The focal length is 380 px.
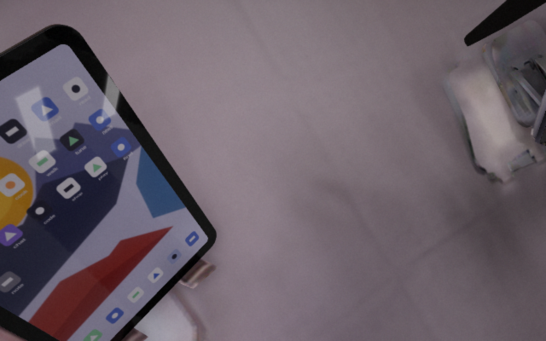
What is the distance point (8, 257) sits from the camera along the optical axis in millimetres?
213

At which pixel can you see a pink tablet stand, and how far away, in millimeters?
[201, 268], 314 millimeters

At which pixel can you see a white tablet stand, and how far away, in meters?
[523, 86], 0.495 meters

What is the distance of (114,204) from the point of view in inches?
9.83

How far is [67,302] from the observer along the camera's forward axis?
248 millimetres

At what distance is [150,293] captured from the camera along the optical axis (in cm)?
29.5

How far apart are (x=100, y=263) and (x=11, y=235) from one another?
60 millimetres

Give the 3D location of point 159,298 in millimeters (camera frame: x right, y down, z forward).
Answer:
(-92, 103, 302)

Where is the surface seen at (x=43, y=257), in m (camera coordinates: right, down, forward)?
(-0.139, 0.053, 0.227)

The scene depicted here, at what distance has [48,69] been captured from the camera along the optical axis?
7.83 inches

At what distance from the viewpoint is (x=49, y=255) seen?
0.754 feet

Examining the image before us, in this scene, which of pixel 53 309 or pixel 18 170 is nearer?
pixel 18 170

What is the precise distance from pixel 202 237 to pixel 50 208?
0.123 meters

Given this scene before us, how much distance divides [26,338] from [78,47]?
7.13 inches

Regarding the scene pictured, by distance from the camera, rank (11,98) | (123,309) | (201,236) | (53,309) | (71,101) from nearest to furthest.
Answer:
(11,98), (71,101), (53,309), (123,309), (201,236)

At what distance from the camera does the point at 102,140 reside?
0.231 metres

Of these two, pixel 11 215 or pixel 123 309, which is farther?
pixel 123 309

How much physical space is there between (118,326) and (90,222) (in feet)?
0.306

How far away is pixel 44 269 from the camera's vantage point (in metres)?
0.230
